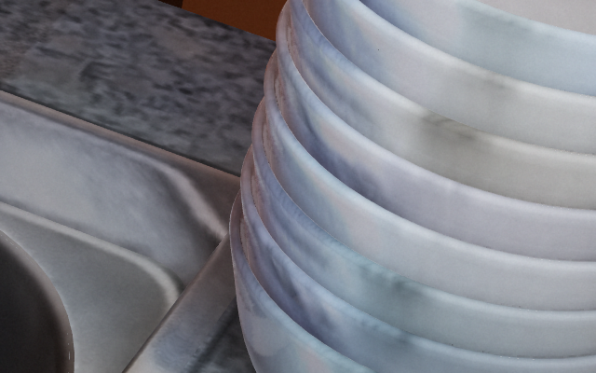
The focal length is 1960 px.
dist the surface at [283, 133] to the surface at [328, 151]:
16 millimetres
dist the surface at [384, 359] to the surface at [434, 315]:
19 millimetres
dist the surface at [500, 83] to the surface at [296, 129]:
65 millimetres
the surface at [283, 133] observed depth:
457 millimetres
the surface at [434, 315] distance from viewpoint:
444 millimetres
the surface at [500, 83] camera depth:
409 millimetres
